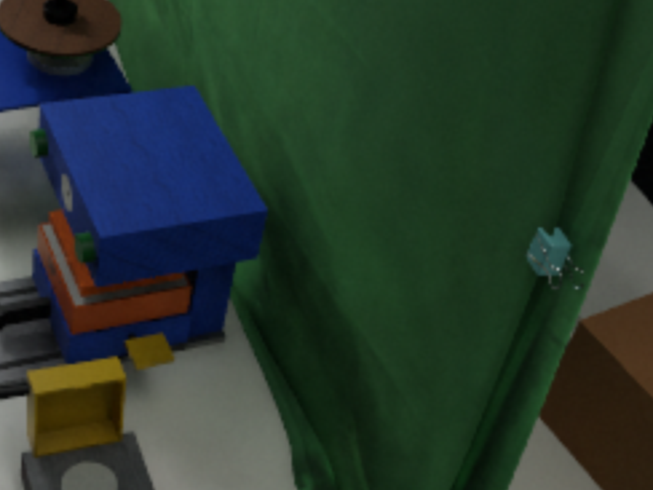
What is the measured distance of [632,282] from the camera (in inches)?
65.77

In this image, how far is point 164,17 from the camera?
5.353ft

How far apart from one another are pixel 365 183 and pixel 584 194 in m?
0.31

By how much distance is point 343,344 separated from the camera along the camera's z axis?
1.29m

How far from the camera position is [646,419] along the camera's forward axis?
1.31 metres

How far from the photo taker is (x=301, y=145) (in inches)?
51.60

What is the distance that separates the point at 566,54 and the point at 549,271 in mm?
170

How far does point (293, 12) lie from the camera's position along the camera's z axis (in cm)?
127.6

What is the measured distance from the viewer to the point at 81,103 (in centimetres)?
133.6

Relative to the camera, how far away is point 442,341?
1.10 metres

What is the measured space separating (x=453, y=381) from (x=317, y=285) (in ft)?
0.90

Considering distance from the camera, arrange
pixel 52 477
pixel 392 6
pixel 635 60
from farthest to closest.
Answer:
pixel 52 477, pixel 392 6, pixel 635 60

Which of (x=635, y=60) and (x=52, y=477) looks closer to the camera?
(x=635, y=60)

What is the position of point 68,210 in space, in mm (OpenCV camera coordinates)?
(-272, -37, 1286)

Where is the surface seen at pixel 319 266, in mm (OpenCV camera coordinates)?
(-7, 23, 1315)

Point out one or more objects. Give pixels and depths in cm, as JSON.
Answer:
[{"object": "green cloth", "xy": [651, 44], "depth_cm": 83.6}, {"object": "disc", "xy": [41, 41], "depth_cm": 150.6}, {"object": "machine", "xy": [167, 282], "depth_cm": 136.0}]

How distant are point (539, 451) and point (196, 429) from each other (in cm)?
39.8
